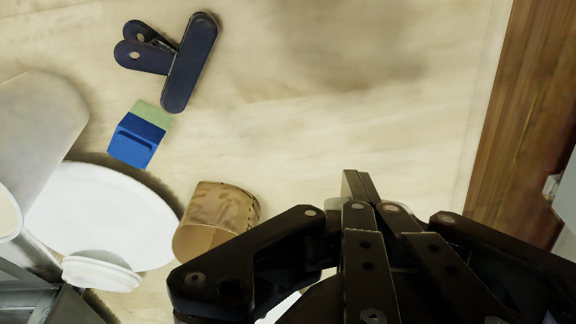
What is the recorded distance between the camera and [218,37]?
0.794 ft

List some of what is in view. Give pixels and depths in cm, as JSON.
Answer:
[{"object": "white cup lid", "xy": [73, 265], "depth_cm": 38.2}, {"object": "dark clip", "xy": [193, 40], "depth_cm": 22.9}]

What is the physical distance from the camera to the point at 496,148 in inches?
53.68

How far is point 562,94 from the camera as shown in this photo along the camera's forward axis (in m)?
1.20

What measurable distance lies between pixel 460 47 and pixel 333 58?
91mm

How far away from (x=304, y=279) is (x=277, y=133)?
188 millimetres

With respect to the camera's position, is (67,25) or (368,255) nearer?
(368,255)

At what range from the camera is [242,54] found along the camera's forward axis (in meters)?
0.25

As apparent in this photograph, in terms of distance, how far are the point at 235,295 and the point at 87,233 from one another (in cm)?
37.7

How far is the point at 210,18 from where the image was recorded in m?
0.22

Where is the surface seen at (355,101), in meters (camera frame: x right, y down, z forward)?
(0.055, -0.049, 0.269)

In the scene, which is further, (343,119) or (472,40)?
(343,119)

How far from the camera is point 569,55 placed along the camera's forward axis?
1117mm

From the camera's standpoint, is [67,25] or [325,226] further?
[67,25]

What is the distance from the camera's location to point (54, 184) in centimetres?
33.2

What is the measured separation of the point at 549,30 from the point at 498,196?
0.75 metres

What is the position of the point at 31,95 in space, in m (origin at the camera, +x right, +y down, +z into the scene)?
(-0.183, -0.047, 0.235)

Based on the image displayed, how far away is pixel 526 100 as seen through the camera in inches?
48.26
